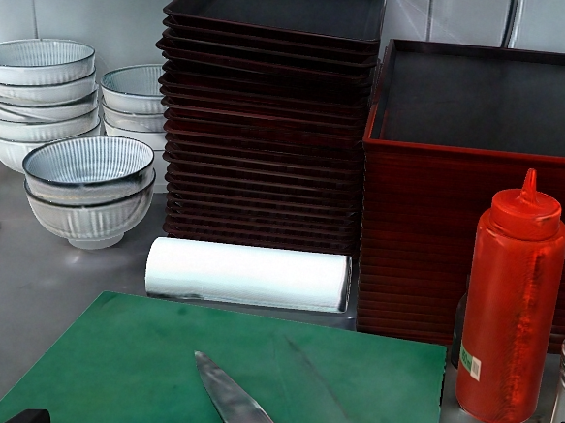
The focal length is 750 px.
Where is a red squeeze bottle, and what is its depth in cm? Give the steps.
Position in the image: (501, 261)
Endpoints: (465, 312), (551, 326)
Span in pixels = √((551 − 465)² + (326 − 312)²) = 87 px
Physical span ≈ 7.6 cm
Depth = focal length × physical span ÷ span in pixels = 750 × 7.6 ÷ 87 = 65.5 cm
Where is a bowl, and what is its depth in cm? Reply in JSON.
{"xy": [57, 176], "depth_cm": 98.0}
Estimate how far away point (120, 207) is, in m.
0.901
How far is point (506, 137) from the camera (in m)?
0.792
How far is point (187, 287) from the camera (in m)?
0.827
